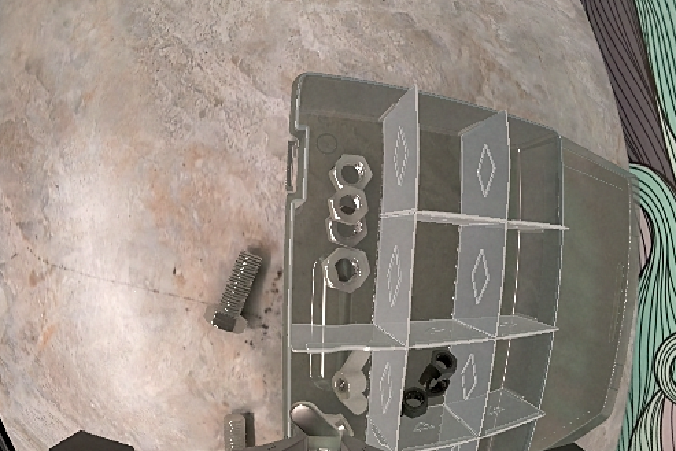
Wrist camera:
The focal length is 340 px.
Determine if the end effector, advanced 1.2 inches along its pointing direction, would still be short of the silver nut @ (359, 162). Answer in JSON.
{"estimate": true}
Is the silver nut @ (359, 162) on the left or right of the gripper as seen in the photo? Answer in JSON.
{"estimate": "right"}
